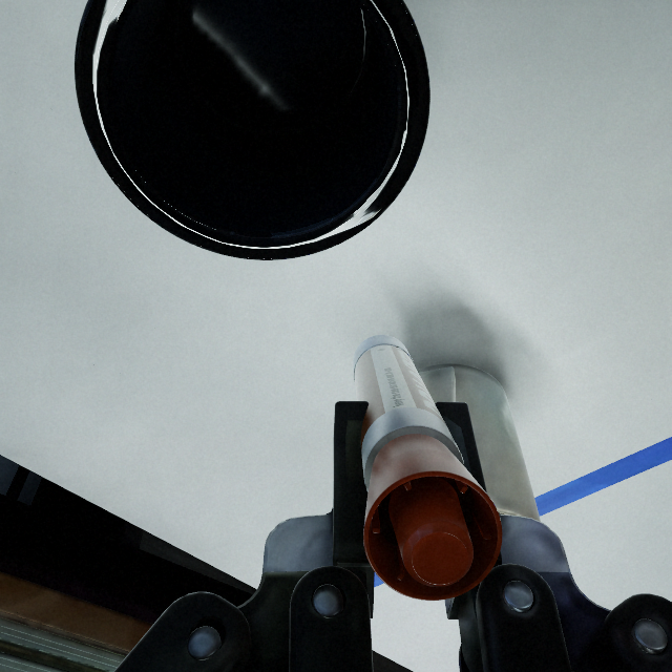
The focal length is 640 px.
What's the z-distance of the cylinder located at (377, 361) from the camera?
16.2 cm
Depth of the point at (317, 494) from the viewer?
46.2 cm
camera distance: the point at (69, 417) less than the point at (68, 24)?
No
Estimate the camera's range to the point at (58, 581).
52.5 cm
What's the extra depth of the point at (198, 477) beyond the point at (373, 264)?
11.6 cm
How much distance lies between the cylinder located at (377, 361) and the point at (317, 494), point to point?
32.0 cm
Compute the depth of the point at (357, 143) in camera coordinates.
23.5 cm
